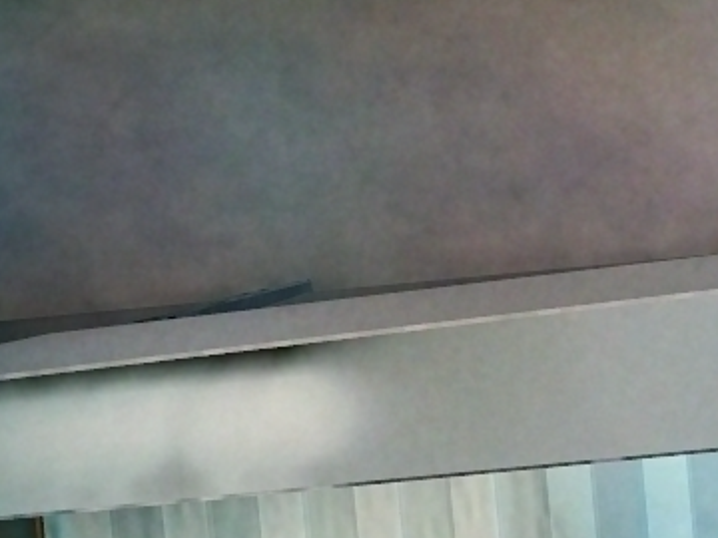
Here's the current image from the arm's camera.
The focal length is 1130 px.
1. How much distance separates the camera from the spot at pixel <511, 68>?
1) 0.470 meters 2) 1.176 meters 3) 0.297 meters 4) 0.744 meters
4
2. what is distance of the spot at pixel <208, 74> to the camera
1) 0.756 meters 2) 1.475 meters 3) 0.387 meters
1
3. From where this photo was taken, how far away is the spot at pixel <338, 230>?
1) 0.752 meters 2) 1.107 meters
1
4. Estimate, in the real 3D scene, the distance from the spot at pixel <387, 56> to the spot at pixel <66, 162>.
1) 0.400 meters 2) 0.224 meters
2
